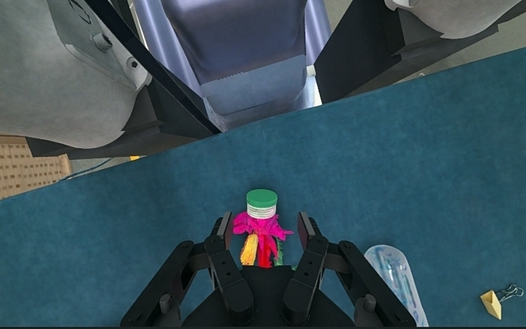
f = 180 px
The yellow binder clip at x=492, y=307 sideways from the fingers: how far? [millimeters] It's 343 mm right.
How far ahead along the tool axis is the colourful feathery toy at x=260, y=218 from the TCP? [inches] Roughly 2.0 in.
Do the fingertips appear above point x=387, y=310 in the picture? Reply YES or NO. YES.
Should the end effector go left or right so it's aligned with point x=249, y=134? Left, no doubt.
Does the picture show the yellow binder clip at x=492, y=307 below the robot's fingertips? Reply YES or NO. YES.
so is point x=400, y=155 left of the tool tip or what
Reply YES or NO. NO
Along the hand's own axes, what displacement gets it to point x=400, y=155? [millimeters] It's 199 mm right, 42 mm up and 103 mm forward in the gripper's frame.
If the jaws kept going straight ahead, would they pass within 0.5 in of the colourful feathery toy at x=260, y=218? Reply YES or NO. NO
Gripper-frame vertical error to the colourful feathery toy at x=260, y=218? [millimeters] Shift 31 mm down.
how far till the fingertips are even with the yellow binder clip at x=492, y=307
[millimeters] Approx. 46 mm.
